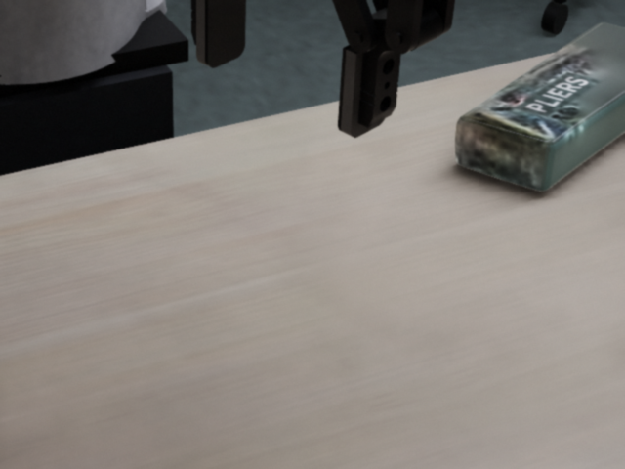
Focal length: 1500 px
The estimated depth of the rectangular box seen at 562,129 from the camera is 0.821 metres.
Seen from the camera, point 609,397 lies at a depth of 0.684 metres.
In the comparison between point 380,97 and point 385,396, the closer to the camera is point 380,97.
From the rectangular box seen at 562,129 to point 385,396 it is 0.218 metres.
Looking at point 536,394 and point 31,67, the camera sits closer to point 536,394.
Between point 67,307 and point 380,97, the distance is 0.232 metres.
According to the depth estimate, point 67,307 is 0.726 metres from the camera.
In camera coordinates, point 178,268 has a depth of 0.756 metres.
